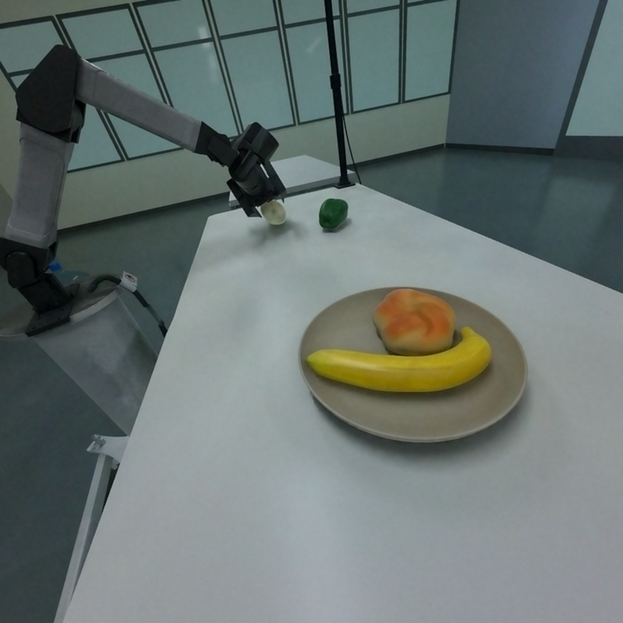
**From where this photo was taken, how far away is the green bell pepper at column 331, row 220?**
66.2 centimetres.

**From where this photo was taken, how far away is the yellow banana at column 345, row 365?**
26.7 centimetres.

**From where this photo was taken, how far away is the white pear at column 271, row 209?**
76.0 centimetres.

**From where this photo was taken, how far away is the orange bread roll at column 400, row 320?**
30.1 centimetres.

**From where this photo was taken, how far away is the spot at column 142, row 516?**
22.5 centimetres.

